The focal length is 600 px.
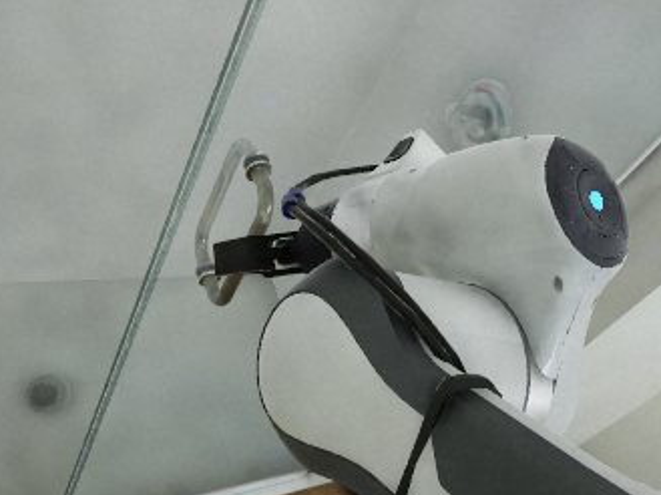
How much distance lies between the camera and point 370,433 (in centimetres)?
23.9

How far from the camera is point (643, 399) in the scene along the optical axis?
182.3 centimetres

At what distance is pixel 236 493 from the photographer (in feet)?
5.324

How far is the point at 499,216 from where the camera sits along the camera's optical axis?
299mm

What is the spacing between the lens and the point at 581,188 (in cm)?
29.3

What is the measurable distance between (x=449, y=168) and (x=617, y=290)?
2.859 feet

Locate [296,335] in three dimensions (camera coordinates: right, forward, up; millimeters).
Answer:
(-15, 271, -38)

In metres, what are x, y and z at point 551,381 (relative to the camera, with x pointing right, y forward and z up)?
(0.113, 0.309, -0.067)

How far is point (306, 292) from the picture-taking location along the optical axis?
0.281 metres

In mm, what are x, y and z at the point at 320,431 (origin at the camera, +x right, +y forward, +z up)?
(-4, 258, -77)

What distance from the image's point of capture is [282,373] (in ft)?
0.897

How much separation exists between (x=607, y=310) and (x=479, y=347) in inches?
36.15

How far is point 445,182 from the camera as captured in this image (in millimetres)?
331

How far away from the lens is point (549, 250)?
0.287 metres

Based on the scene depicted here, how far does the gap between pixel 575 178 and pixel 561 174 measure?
10 mm
